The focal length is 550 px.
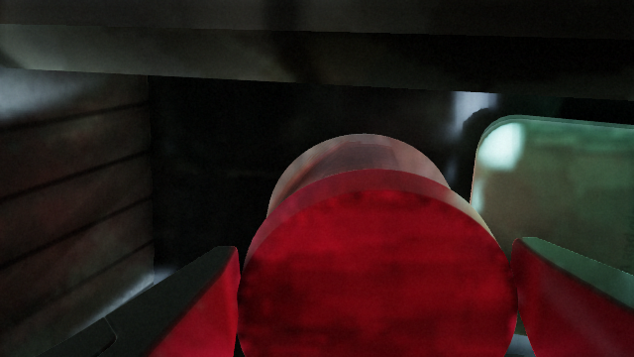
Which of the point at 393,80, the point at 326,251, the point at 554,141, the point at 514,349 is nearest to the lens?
the point at 393,80

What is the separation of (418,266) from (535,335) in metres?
0.023

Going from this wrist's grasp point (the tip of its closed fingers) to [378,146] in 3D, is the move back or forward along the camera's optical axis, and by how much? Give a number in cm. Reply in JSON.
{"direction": "forward", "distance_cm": 1.8}

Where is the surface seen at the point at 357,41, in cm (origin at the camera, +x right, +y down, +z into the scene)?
(0.1, -0.5, 1.9)

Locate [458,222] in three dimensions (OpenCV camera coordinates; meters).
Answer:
(0.025, 0.008, 0.097)

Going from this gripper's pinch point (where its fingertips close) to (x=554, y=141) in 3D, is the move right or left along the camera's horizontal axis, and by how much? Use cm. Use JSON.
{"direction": "right", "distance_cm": 4.3}

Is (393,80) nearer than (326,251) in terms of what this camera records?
Yes

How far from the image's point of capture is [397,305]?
0.340 ft

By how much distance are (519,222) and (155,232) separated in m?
0.116

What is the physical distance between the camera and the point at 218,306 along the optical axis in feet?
0.292

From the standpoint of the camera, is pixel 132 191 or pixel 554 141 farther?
pixel 132 191

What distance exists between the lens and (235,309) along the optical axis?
0.332 ft

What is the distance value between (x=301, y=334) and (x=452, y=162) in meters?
0.069

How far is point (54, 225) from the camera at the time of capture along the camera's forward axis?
139 millimetres

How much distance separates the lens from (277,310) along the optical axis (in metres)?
0.104

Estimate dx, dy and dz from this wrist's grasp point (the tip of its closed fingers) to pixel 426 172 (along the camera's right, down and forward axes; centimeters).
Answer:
(1.5, -1.9, 1.2)

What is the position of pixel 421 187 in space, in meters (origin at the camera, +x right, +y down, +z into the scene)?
(0.019, 0.002, 0.099)

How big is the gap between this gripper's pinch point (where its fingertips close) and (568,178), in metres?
0.052

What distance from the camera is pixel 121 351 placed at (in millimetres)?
64

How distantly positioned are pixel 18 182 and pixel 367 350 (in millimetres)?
88

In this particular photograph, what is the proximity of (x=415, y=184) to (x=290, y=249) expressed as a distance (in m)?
0.026

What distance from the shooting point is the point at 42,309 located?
0.456 ft

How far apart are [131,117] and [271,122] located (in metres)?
0.043

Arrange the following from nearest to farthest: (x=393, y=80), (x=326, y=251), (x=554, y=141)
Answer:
(x=393, y=80), (x=326, y=251), (x=554, y=141)

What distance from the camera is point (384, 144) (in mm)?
129

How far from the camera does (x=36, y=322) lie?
13.7 centimetres

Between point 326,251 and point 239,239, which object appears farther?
point 239,239
